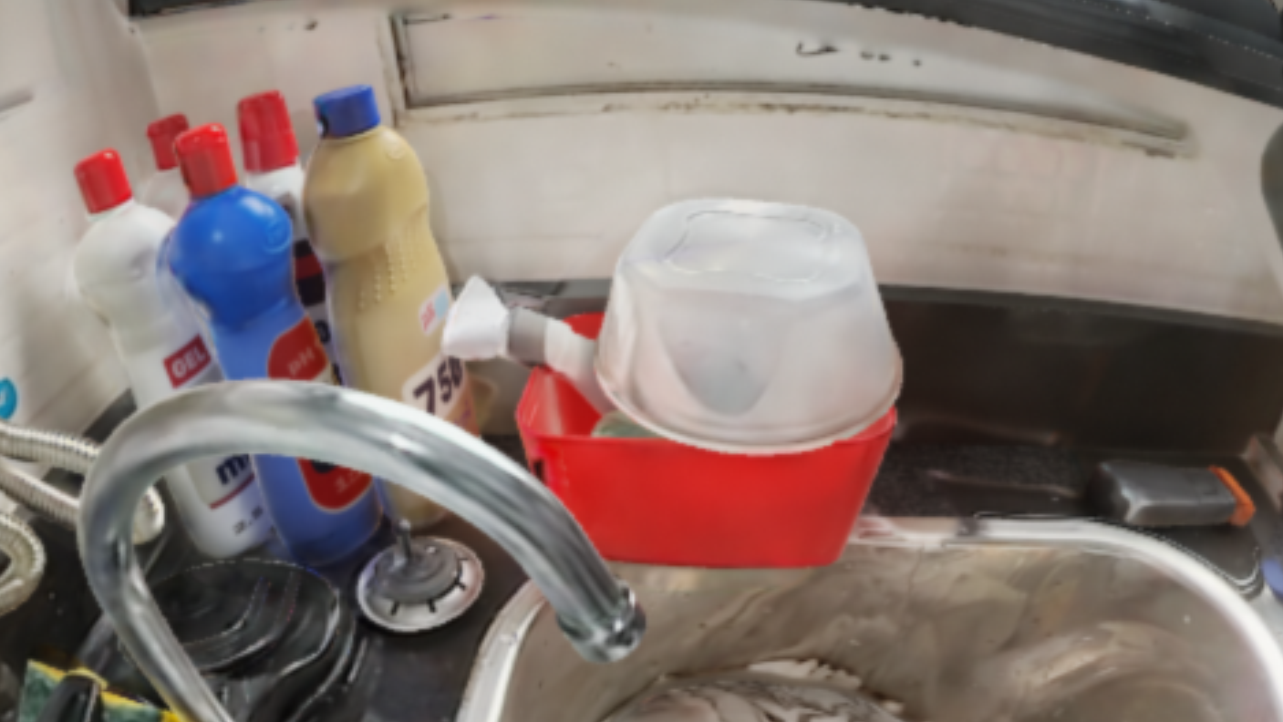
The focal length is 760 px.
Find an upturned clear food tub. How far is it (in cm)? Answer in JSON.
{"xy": [696, 277], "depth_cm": 30.8}
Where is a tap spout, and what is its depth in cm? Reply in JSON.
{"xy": [458, 471], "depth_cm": 14.7}
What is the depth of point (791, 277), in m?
0.30
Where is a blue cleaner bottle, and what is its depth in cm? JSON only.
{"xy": [263, 315], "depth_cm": 34.4}
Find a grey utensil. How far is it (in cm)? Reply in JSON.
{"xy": [1142, 490], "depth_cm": 34.9}
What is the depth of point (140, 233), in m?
0.33
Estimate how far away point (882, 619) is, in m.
0.42
